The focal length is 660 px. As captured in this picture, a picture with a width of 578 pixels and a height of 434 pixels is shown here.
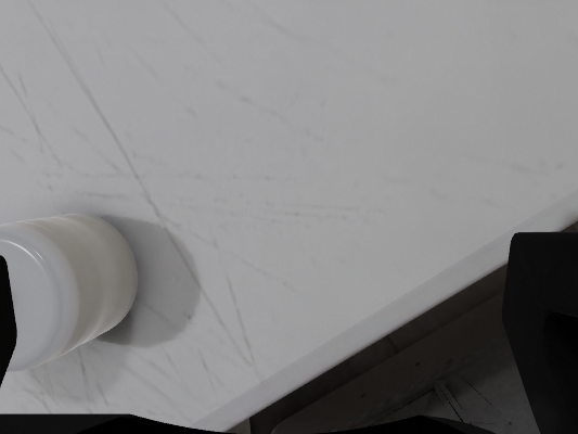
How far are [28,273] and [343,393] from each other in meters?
0.750

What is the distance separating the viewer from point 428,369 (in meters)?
0.777

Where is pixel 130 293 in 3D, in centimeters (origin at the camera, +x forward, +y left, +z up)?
(27.3, 6.6, -3.2)

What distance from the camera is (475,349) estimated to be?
2.422 feet

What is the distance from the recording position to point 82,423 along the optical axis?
0.054 ft

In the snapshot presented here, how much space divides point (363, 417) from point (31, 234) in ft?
2.011

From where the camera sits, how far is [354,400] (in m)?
0.849

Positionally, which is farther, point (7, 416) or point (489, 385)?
point (489, 385)

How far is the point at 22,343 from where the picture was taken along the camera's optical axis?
228 mm

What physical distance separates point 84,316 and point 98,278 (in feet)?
0.050

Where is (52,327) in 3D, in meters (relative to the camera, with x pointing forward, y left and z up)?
(0.225, 0.081, -0.038)

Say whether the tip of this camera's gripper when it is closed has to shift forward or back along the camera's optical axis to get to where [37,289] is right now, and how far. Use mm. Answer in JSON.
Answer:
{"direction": "forward", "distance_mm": 127}

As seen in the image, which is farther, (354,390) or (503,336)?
(354,390)

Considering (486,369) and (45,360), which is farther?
(486,369)

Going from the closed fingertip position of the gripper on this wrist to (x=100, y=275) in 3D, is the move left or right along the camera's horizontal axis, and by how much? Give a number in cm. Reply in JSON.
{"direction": "left", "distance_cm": 6.6}

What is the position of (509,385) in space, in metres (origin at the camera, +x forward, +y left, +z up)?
(0.732, -0.243, -0.186)

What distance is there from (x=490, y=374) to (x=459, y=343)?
71mm

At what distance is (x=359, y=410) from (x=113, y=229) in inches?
23.09

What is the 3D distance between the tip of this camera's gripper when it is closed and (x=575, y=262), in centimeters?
4.4

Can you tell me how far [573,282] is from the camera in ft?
0.253

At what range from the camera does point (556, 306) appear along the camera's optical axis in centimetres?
8.1

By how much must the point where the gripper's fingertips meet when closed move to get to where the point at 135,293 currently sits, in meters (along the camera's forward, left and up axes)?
(0.179, 0.061, -0.022)

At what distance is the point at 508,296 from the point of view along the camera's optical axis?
98 millimetres

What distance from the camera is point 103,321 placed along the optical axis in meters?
0.257

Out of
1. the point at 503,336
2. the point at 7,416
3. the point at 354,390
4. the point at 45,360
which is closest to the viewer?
the point at 7,416

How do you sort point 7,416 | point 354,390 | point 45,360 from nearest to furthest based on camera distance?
point 7,416 < point 45,360 < point 354,390
